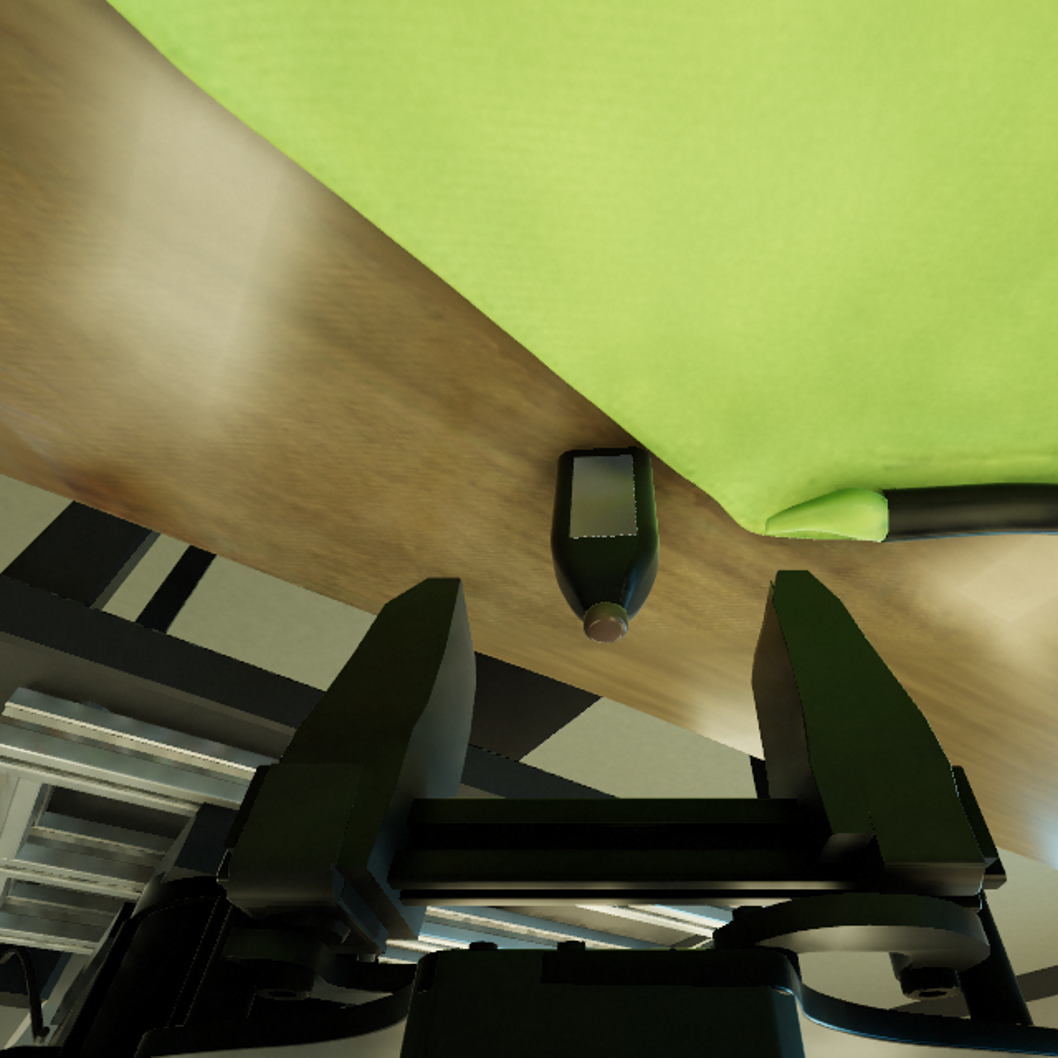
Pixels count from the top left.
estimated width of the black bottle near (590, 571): 2.1 cm
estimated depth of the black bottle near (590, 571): 11.7 cm
